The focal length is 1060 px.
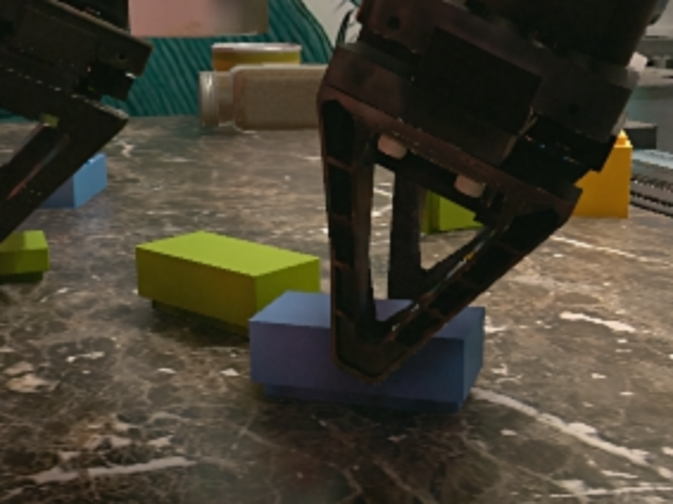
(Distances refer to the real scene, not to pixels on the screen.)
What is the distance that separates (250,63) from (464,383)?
2.042ft

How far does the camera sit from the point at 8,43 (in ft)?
1.24

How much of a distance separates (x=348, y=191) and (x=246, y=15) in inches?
2.35

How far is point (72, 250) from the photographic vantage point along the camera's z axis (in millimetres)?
489

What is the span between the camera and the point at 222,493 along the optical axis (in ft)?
0.85

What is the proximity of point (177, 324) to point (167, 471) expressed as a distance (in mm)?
119

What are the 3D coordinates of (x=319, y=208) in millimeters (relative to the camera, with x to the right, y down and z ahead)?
(-8, -24, 574)

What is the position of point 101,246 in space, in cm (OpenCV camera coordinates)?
(-10.6, -0.3, 49.7)

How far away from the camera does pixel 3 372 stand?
0.34 metres

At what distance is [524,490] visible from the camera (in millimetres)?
254

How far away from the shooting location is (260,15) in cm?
30.4

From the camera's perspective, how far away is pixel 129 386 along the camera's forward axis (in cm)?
32.7

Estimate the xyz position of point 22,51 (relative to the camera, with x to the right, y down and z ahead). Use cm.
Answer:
(-10.7, -6.9, 37.9)

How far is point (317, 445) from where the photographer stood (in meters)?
0.28

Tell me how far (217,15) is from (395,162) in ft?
0.23

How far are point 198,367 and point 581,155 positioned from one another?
5.74 inches

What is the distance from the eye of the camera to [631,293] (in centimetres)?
41.3
